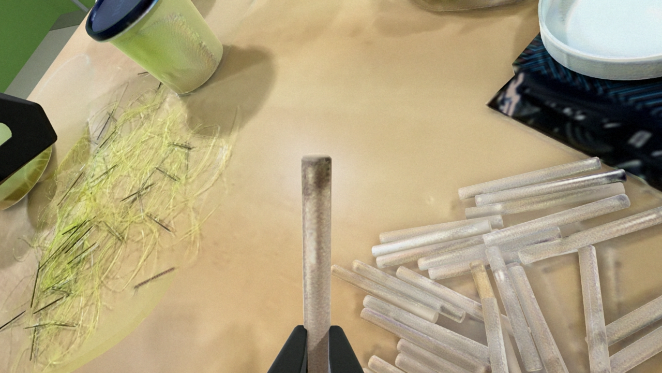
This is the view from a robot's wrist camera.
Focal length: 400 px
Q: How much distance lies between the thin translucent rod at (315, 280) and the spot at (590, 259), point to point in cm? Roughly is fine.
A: approximately 15 centimetres
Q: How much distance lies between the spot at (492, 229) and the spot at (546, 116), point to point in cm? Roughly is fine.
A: approximately 7 centimetres
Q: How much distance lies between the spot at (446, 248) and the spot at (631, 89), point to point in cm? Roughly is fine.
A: approximately 13 centimetres
